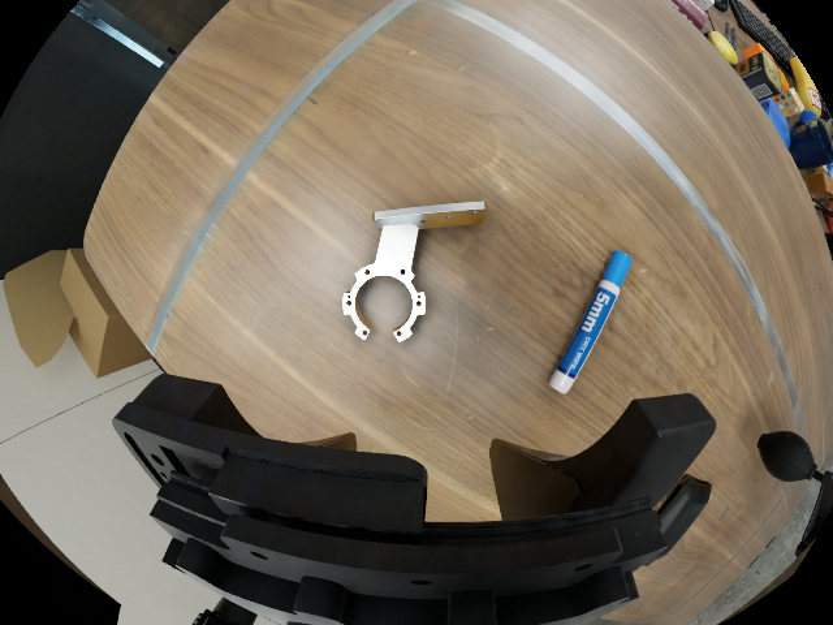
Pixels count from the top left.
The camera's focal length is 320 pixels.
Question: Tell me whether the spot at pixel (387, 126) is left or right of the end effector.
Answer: Left, as far as I can tell.

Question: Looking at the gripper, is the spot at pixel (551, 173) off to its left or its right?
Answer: I'd say right.

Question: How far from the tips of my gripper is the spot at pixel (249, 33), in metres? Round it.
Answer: About 0.40 metres straight-line.

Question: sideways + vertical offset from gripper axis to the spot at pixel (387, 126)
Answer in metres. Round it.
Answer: You'd move 0.03 metres left and 0.16 metres up.

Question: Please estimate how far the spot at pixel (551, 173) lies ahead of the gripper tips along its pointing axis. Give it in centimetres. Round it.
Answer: It's 14 centimetres.

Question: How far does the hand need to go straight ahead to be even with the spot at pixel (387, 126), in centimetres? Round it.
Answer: It's 15 centimetres.

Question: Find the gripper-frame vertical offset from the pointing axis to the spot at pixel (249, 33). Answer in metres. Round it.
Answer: Go 0.30 metres up.

